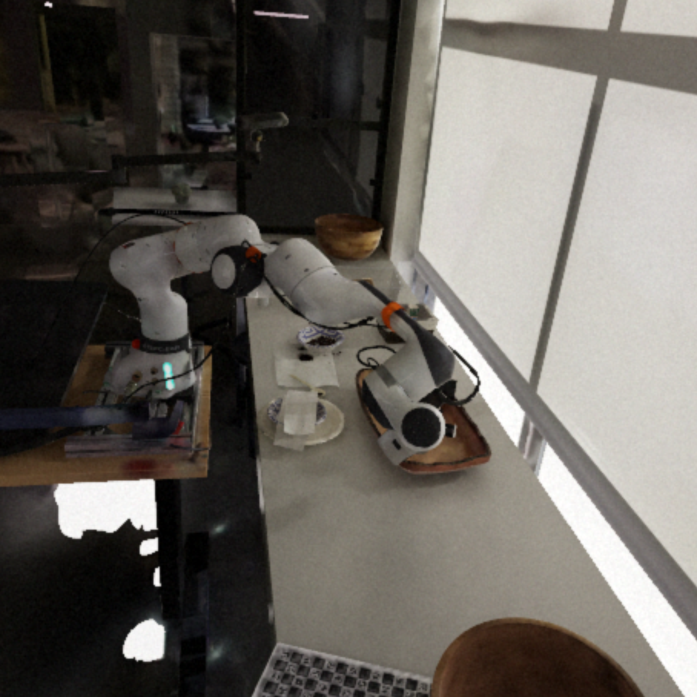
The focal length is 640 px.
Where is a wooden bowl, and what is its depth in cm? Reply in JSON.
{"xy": [333, 235], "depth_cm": 267.2}
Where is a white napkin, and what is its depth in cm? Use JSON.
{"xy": [323, 369], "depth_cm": 190.6}
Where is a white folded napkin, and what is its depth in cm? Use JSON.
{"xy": [297, 407], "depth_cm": 162.8}
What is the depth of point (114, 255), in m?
1.411
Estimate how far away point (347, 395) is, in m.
1.789
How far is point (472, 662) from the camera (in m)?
0.954
